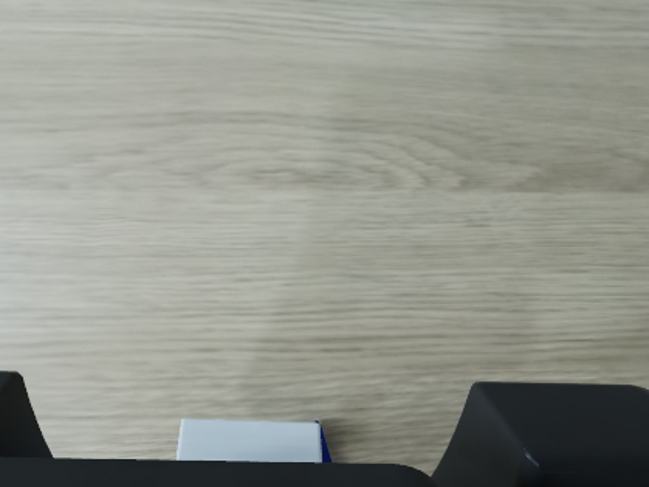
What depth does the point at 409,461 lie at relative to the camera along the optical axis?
199 millimetres

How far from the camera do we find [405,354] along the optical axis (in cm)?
20.4

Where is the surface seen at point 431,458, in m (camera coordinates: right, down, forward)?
(0.040, 0.084, 0.201)

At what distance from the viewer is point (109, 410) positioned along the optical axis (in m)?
0.180

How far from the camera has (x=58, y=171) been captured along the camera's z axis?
0.186m

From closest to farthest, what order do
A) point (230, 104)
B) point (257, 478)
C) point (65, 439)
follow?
point (257, 478)
point (65, 439)
point (230, 104)

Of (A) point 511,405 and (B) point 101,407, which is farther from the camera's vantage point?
(B) point 101,407

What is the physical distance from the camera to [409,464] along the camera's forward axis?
0.199 metres

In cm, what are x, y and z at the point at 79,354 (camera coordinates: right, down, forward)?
(-9.9, 4.4, 18.0)

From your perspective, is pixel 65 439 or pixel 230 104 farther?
pixel 230 104

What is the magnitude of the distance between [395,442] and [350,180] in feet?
0.356

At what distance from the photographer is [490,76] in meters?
0.227

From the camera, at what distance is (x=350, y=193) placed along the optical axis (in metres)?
0.208

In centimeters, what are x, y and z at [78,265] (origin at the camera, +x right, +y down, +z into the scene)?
(-10.4, 0.9, 18.4)

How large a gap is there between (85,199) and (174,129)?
0.049m

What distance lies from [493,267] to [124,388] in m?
0.163

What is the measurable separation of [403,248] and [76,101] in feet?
0.522

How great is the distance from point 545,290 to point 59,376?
20.6 cm

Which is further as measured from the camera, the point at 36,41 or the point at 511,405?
the point at 36,41

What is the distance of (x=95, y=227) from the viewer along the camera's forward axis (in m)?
0.187

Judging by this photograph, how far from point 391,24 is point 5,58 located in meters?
0.181

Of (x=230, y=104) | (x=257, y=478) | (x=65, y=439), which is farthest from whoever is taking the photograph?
(x=230, y=104)

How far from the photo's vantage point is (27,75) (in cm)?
18.8
